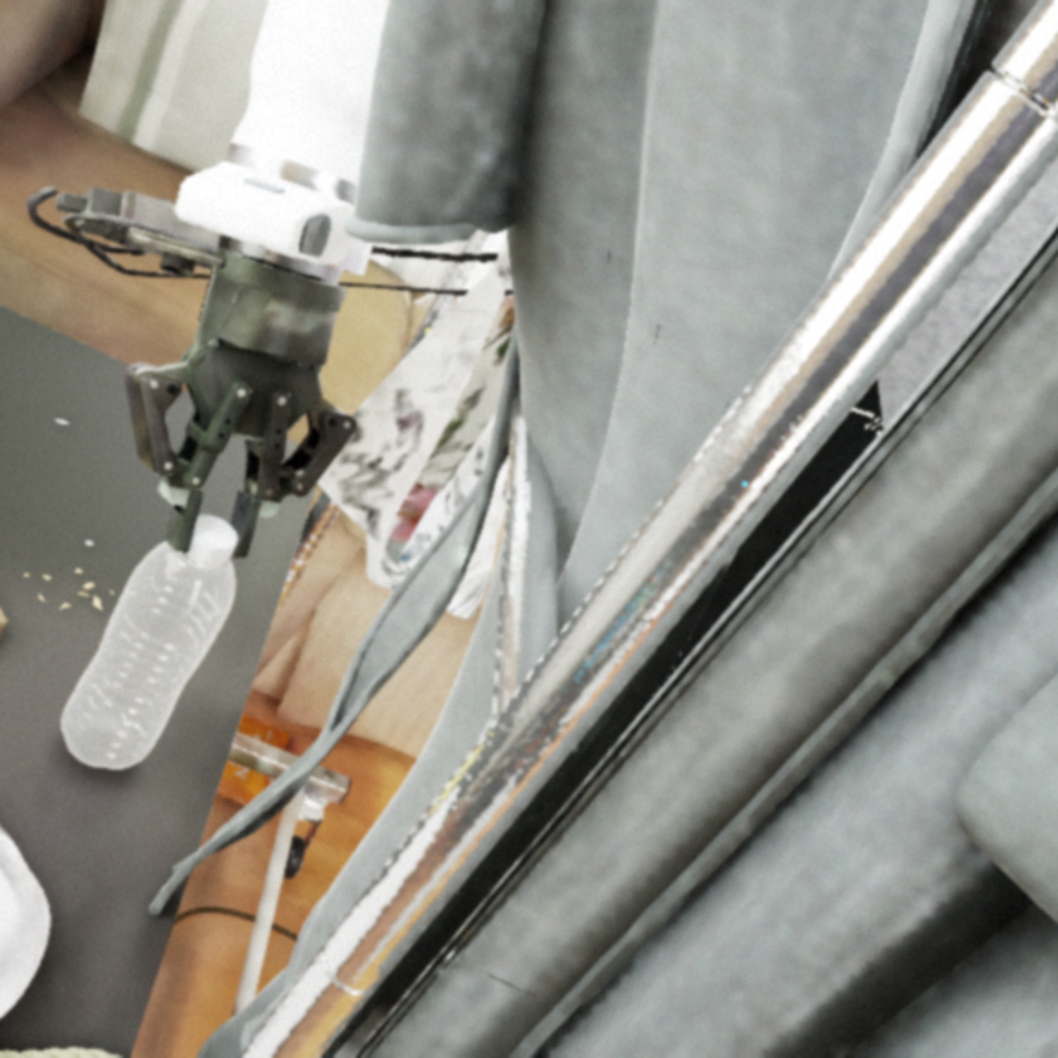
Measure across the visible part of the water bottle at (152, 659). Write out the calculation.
Physical size: about 5.6 cm
Edge pixels: (105, 635), (188, 677)
Size in pixels = sqrt((188 - 105)^2 + (677 - 635)^2) = 93 px
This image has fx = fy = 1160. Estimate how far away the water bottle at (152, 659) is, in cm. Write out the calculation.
Depth = focal length * physical size / size in pixels = 1160 * 5.6 / 93 = 69.8 cm
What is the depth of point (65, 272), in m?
1.194
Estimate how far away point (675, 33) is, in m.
0.353
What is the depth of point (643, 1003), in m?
0.371
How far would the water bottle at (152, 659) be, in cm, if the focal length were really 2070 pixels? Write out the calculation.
Depth = focal length * physical size / size in pixels = 2070 * 5.6 / 93 = 124.6 cm
